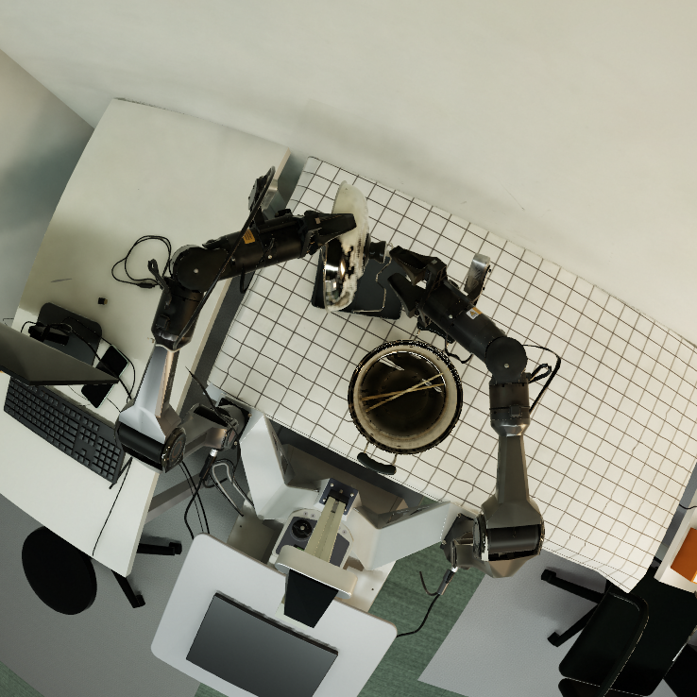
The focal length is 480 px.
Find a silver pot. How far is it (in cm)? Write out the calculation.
Position in the image: (399, 434)
Opposite edges: (357, 429), (453, 365)
Span in the image = sqrt((453 - 357)**2 + (429 - 365)**2) = 115 px
Actual span ~ 22.7 cm
Distance from the camera = focal length * actual span / span in the image = 480 * 22.7 / 115 = 94.7 cm
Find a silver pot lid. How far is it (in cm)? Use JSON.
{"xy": [351, 247], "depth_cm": 66.2}
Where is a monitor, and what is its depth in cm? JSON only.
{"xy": [72, 354], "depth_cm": 106.5}
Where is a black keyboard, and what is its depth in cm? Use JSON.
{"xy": [63, 420], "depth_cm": 105.5}
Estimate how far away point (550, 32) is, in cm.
39.9
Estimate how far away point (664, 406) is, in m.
1.028
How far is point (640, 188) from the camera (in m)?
0.590
